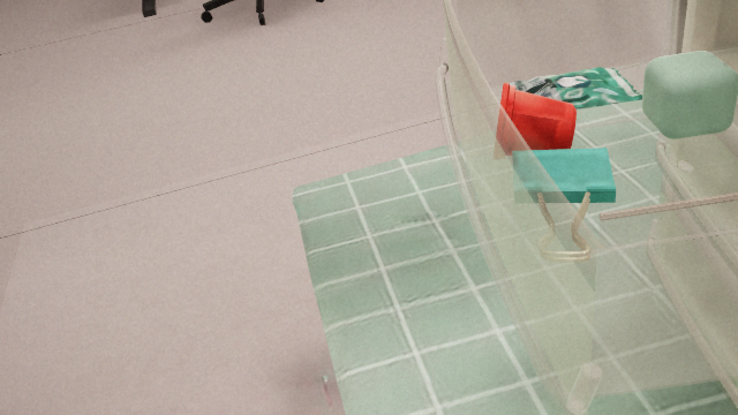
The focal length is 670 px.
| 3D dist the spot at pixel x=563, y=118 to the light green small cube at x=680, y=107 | 0.043 m. |
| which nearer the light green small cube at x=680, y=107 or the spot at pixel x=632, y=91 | The light green small cube at x=680, y=107. |
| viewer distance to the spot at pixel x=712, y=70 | 0.242 m. |
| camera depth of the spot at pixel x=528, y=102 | 0.248 m. |
